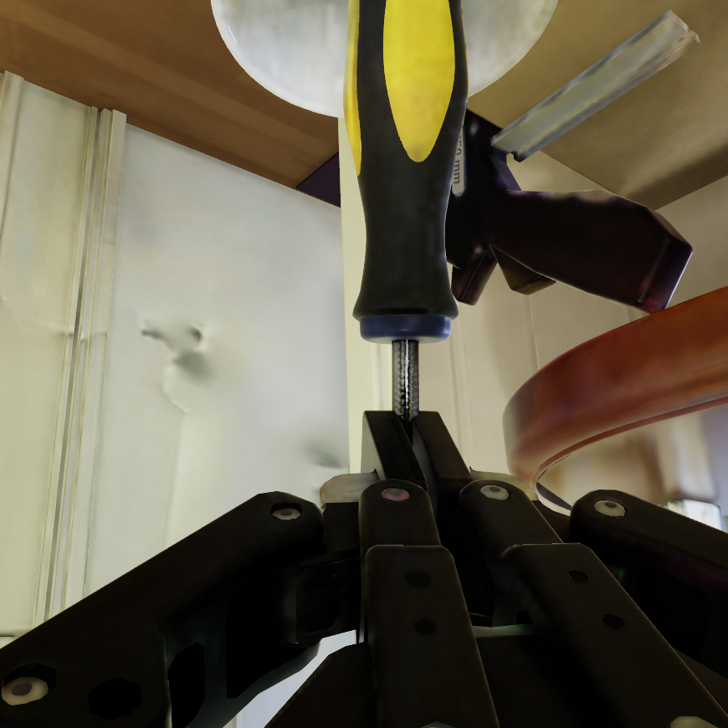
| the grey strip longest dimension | 10 cm |
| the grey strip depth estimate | 32 cm |
